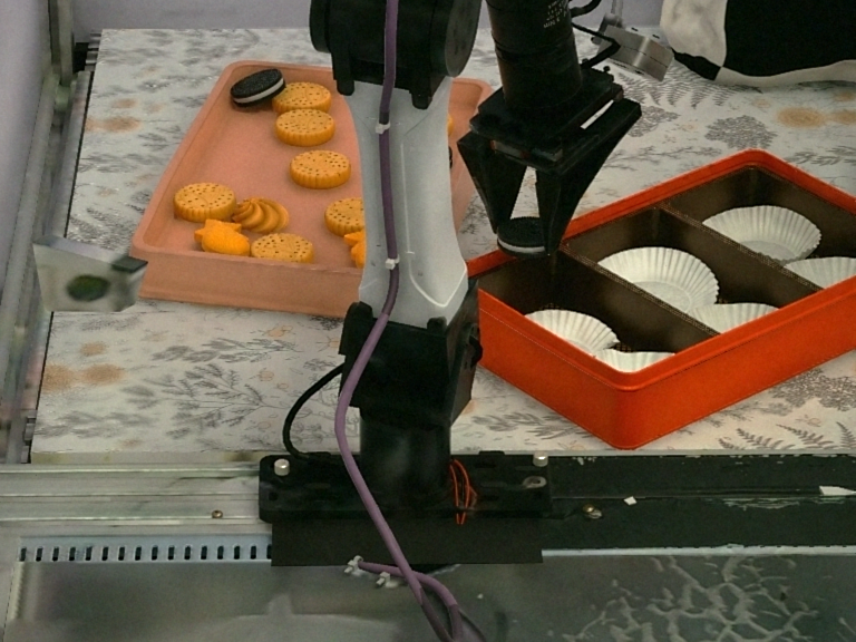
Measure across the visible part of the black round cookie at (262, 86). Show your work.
Actual size ~ 4.5 cm
Endpoints: (233, 98), (283, 78)
Size in the image = sqrt((283 - 233)**2 + (98 - 78)**2) = 54 px
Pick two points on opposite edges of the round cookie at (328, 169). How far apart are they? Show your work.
Actual size ~ 4.9 cm
Endpoints: (289, 169), (351, 169)
Size in the image = 351 - 289 = 62 px
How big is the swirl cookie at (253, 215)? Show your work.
Actual size ~ 4.2 cm
Endpoints: (235, 215), (288, 215)
Size in the image = 288 - 235 = 53 px
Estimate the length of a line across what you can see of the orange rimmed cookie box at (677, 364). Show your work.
Actual size ~ 25.3 cm
Endpoints: (490, 371), (832, 359)
Size in the image = sqrt((832 - 490)**2 + (371 - 359)**2) = 342 px
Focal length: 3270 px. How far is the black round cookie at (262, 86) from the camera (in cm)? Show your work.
Distance = focal length * actual size / size in the image = 3270 * 4.5 / 54 = 272.5 cm
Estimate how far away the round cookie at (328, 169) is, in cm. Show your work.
Distance = focal length * actual size / size in the image = 3270 * 4.9 / 62 = 258.4 cm
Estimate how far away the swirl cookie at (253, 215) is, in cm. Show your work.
Distance = focal length * actual size / size in the image = 3270 * 4.2 / 53 = 259.1 cm
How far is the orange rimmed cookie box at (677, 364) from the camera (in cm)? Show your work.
Distance = focal length * actual size / size in the image = 3270 * 25.3 / 342 = 241.9 cm
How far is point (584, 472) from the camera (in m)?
2.274
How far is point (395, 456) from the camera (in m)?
2.197
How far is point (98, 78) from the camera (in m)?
2.819
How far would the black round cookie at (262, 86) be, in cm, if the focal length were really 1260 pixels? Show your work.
Distance = focal length * actual size / size in the image = 1260 * 4.5 / 54 = 105.0 cm
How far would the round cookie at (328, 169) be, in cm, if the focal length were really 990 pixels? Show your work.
Distance = focal length * actual size / size in the image = 990 * 4.9 / 62 = 78.2 cm
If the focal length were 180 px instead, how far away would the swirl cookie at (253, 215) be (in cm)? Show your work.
Distance = focal length * actual size / size in the image = 180 * 4.2 / 53 = 14.3 cm
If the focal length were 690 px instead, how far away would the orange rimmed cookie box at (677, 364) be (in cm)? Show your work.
Distance = focal length * actual size / size in the image = 690 * 25.3 / 342 = 51.0 cm
